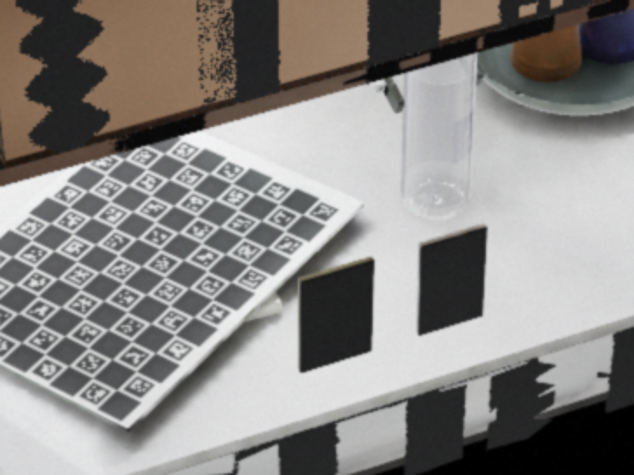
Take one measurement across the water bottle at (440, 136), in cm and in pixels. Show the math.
Actual size: about 7.1 cm
Endpoints: (402, 134), (473, 138)
Size in pixels = sqrt((473 - 402)^2 + (138 - 134)^2) = 71 px
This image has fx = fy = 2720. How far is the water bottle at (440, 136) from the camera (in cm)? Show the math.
Depth = focal length * actual size / size in pixels = 2720 * 7.1 / 71 = 272.0 cm
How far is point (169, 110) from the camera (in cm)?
214.1
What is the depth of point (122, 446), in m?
2.586
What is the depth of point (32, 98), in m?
2.066
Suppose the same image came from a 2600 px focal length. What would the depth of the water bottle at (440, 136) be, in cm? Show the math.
Depth = focal length * actual size / size in pixels = 2600 * 7.1 / 71 = 260.0 cm
